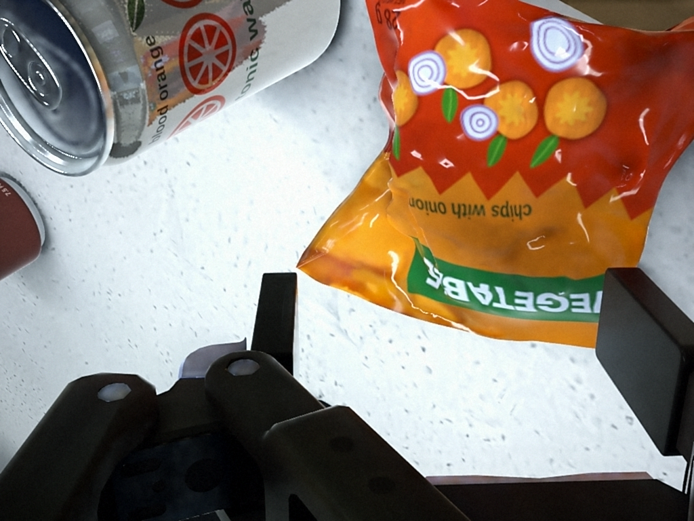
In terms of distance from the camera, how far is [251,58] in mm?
230

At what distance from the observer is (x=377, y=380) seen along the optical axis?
1.162 feet

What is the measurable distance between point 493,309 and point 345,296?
11.0 cm

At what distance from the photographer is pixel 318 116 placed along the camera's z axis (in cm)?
29.7

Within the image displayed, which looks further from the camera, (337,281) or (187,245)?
(187,245)

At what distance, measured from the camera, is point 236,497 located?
0.12 meters

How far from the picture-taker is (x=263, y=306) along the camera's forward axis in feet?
0.48

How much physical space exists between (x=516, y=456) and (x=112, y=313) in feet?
0.83

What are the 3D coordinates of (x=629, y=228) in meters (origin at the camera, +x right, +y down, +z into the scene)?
(0.073, -0.008, 0.207)

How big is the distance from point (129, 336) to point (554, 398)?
0.869 ft

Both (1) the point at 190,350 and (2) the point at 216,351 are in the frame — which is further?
(1) the point at 190,350

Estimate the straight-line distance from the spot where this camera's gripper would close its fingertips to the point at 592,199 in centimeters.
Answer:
5.5

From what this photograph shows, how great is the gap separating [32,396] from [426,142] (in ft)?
1.59

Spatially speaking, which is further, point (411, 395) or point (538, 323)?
point (411, 395)

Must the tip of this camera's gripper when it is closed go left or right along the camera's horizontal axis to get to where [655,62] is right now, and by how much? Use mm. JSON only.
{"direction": "right", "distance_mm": 51}

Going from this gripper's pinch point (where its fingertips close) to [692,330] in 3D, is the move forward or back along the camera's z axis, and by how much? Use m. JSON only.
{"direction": "back", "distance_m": 0.036}

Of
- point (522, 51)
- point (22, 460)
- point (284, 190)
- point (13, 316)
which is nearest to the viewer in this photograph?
point (22, 460)

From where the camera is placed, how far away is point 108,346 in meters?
0.49

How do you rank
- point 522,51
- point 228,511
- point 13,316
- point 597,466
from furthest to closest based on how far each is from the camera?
1. point 13,316
2. point 597,466
3. point 522,51
4. point 228,511

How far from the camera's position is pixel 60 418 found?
0.352 ft

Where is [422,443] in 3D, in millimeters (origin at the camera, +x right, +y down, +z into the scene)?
(34, 81, 357)

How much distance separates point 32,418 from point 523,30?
550mm

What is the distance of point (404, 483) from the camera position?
89 mm

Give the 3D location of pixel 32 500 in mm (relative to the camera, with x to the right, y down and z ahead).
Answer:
(-36, 28, 92)

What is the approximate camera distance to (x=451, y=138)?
0.21 metres

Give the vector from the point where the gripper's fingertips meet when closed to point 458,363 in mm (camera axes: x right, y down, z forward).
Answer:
(23, 32, 145)
